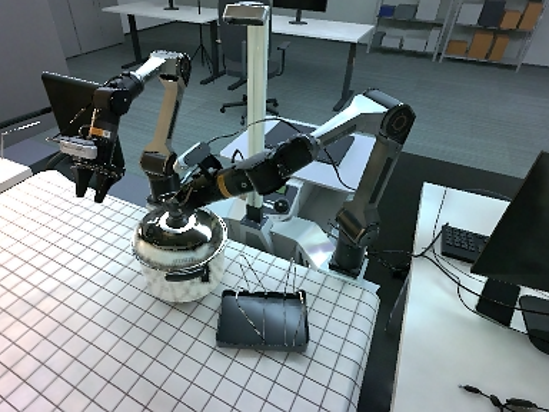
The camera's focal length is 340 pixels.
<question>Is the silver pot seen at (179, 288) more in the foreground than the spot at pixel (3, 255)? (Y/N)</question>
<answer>Y</answer>
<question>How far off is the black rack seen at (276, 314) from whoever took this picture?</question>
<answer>~79.7 centimetres</answer>
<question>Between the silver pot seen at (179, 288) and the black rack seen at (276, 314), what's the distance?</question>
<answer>~23.1 centimetres</answer>
